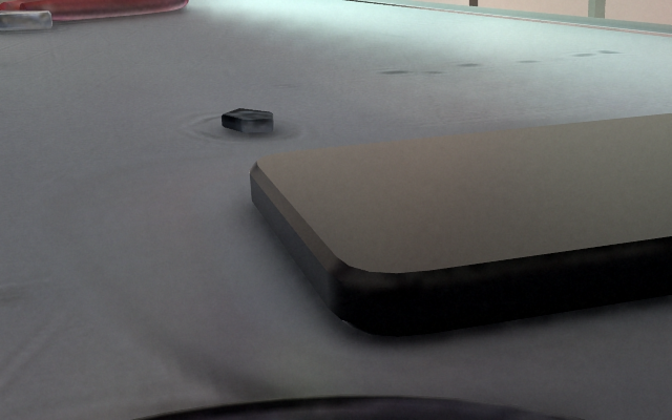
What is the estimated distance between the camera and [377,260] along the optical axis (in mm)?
104

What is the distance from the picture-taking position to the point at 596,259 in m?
0.105

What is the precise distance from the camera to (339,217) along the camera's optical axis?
12.1cm

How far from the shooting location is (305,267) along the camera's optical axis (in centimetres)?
11.8

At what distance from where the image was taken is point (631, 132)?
167 millimetres

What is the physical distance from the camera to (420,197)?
0.129m

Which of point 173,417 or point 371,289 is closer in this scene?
point 173,417

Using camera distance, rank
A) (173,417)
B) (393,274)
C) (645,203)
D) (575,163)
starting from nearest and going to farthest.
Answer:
(173,417)
(393,274)
(645,203)
(575,163)

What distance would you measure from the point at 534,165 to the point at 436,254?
0.156ft

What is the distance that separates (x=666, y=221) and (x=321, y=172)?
0.057 metres

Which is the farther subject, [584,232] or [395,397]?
[584,232]

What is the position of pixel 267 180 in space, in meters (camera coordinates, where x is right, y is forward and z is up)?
(-0.011, 0.144, 0.005)

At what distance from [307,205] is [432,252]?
0.092ft

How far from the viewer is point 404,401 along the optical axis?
0.070 metres

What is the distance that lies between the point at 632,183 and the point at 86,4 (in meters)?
0.624

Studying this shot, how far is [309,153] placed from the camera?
161mm

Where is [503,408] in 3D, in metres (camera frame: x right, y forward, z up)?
(0.013, 0.068, -0.016)
